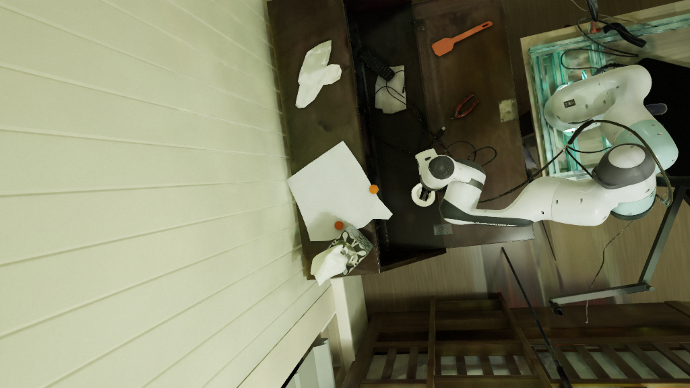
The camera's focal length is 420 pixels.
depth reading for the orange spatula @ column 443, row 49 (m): 1.63
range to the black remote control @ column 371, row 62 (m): 1.66
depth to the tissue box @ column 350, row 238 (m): 1.34
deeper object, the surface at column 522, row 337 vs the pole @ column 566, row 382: surface at column 522, row 337
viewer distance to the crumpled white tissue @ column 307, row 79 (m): 1.48
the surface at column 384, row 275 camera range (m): 2.54
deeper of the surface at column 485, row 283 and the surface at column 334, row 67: surface at column 485, row 283
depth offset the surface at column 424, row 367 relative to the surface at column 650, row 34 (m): 0.34
